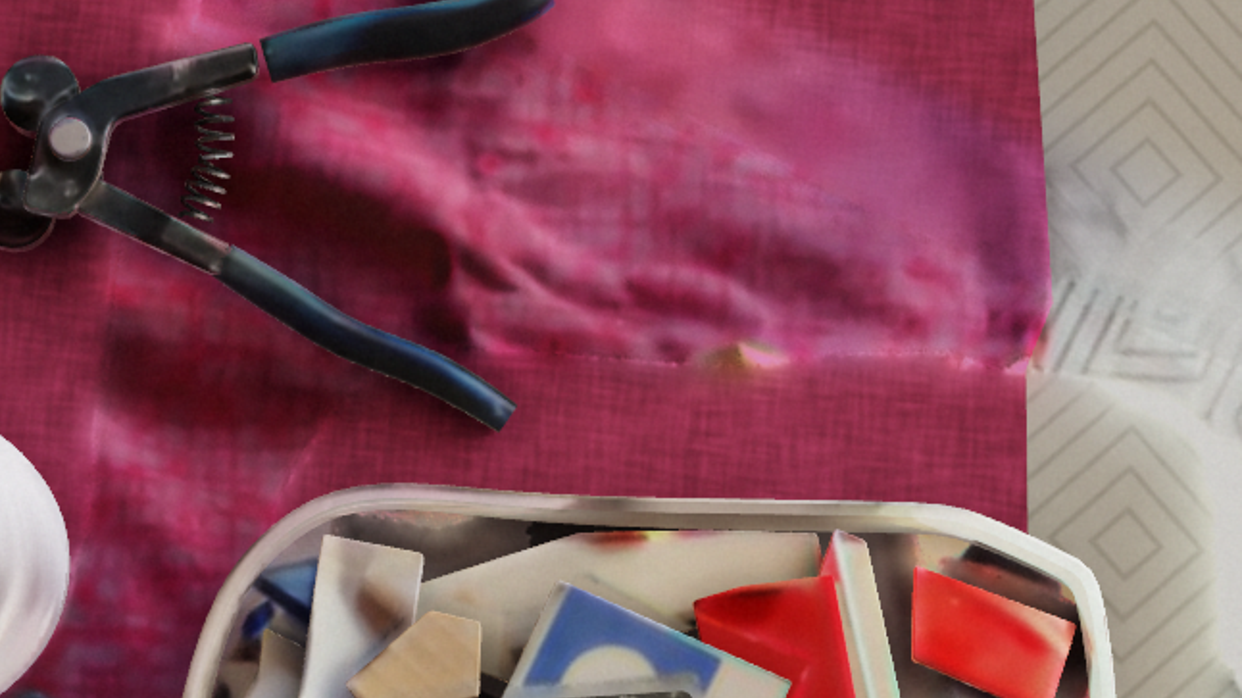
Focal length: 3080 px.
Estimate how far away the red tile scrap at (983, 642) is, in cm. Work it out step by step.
True size ~ 4.3 cm
Edges: (913, 616), (1061, 671)
Apparent size = sqrt((1061 - 913)**2 + (671 - 616)**2) = 158 px
Distance from the camera = focal length * true size / apparent size = 3080 * 4.3 / 158 = 83.8 cm
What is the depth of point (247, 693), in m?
0.84
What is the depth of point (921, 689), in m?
0.84
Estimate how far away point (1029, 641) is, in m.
0.84
